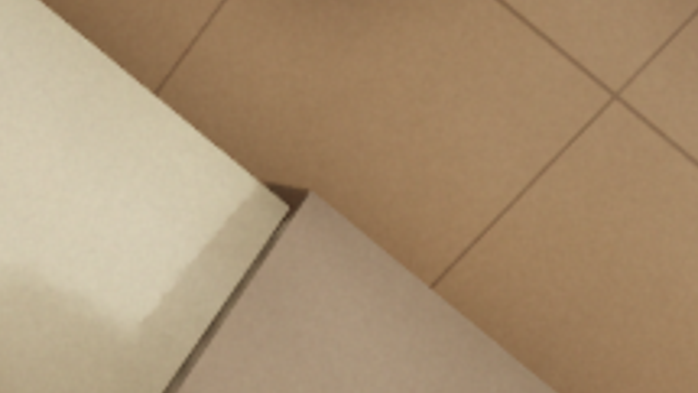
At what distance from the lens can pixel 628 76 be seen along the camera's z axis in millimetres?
970

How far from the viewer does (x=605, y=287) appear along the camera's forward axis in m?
1.025

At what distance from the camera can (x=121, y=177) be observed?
87.9cm

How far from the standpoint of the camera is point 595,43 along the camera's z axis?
0.967 meters

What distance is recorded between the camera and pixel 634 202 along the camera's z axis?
3.280 feet

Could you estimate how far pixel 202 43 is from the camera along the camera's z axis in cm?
101.9

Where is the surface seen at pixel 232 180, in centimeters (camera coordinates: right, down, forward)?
(-10.2, -1.4, 101.1)

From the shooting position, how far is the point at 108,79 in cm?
100.0

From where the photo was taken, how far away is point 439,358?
948mm

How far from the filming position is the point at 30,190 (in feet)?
2.549
